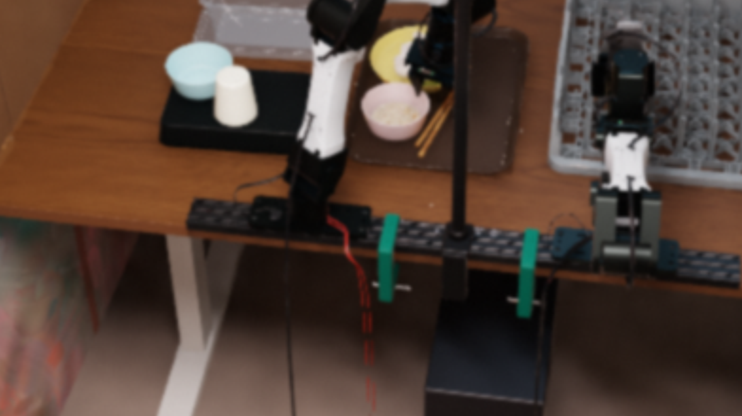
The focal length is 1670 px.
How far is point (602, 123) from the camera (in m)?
2.565
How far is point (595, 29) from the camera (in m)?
3.043
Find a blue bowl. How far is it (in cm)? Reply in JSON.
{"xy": [182, 69], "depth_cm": 300.8}
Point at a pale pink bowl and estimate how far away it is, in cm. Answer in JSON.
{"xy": [383, 91], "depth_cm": 297.2}
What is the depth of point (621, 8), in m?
3.167
